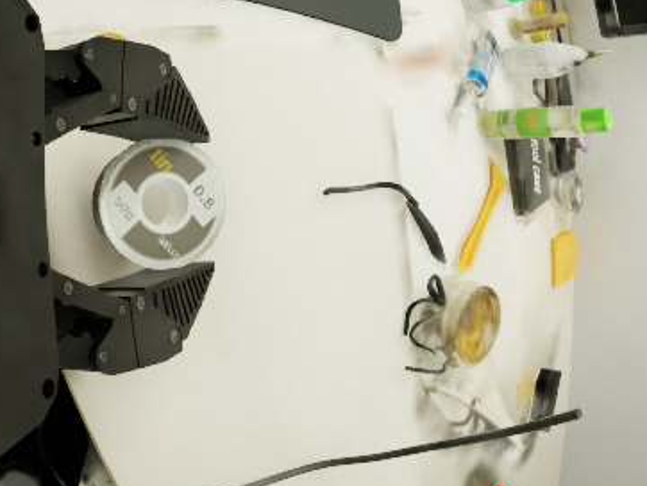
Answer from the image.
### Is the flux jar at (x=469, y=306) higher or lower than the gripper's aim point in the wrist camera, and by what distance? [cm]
down by 8.8

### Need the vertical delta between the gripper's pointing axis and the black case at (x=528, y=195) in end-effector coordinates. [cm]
up by 1.1

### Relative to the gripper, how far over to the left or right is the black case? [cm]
right by 25.1

